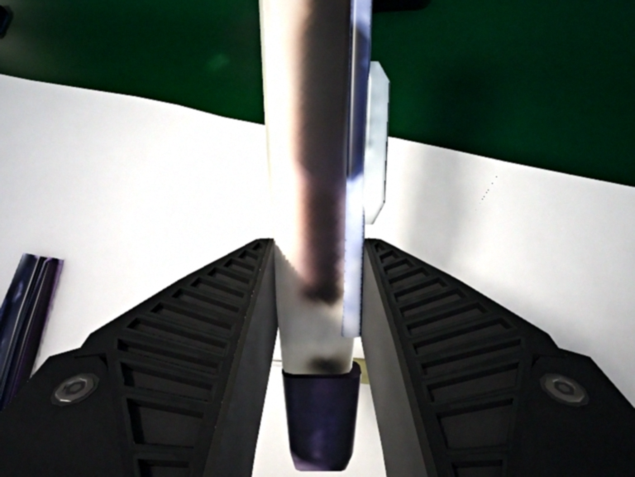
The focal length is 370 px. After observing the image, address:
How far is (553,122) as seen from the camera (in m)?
0.204

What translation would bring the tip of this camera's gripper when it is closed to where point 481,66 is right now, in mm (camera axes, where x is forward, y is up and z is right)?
(126, 116, 99)

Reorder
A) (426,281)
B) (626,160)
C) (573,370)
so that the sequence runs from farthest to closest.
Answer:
1. (626,160)
2. (426,281)
3. (573,370)

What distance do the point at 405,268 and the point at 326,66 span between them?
48 millimetres

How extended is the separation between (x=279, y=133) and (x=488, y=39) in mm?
207

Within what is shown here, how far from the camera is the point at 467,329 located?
0.202ft

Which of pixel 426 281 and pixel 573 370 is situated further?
pixel 426 281

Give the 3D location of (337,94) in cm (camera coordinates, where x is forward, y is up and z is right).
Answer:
(8.2, 3.2, 0.5)

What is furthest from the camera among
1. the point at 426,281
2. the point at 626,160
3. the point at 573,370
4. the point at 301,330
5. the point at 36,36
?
the point at 36,36

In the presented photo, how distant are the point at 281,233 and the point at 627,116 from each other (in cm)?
21.2

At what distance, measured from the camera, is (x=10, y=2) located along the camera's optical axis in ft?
1.222

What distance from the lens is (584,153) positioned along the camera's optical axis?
0.643 ft

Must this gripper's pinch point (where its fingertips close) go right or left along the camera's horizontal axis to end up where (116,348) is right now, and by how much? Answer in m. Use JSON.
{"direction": "left", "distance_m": 0.031}

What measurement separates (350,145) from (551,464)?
0.067 metres

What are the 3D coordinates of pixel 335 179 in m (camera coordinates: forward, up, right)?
(0.086, 0.014, 0.004)

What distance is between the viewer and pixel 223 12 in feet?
0.956

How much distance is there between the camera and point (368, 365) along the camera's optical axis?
0.281ft

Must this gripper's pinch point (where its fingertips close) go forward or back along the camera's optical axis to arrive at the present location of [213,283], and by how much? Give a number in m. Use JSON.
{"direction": "back", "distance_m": 0.023}

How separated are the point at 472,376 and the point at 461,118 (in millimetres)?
199

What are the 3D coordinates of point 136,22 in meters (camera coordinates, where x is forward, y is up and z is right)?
(0.315, 0.184, -0.154)

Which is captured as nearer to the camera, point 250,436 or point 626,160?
point 250,436

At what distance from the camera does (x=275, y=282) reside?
0.096 m

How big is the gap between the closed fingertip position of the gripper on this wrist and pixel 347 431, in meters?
0.045

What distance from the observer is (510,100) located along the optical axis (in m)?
0.213

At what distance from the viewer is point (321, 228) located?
89 mm

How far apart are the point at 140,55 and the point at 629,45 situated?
0.337 metres

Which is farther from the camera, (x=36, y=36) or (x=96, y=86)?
(x=36, y=36)
